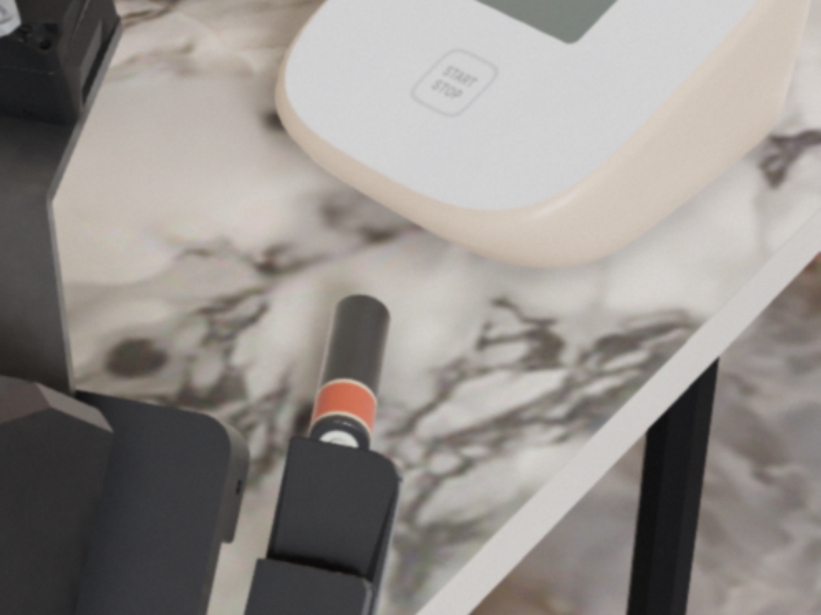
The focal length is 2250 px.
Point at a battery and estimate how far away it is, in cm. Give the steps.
Pixel: (341, 386)
Edge pixels: (322, 364), (381, 375)
Apparent size = √((381 − 322)² + (375 − 364)²) = 60 px
True size ≈ 1.4 cm
Distance = focal length × true size / apparent size = 2250 × 1.4 / 60 = 52.5 cm
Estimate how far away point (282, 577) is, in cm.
37.6
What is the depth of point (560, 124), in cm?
54.9
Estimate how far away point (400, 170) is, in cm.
55.7
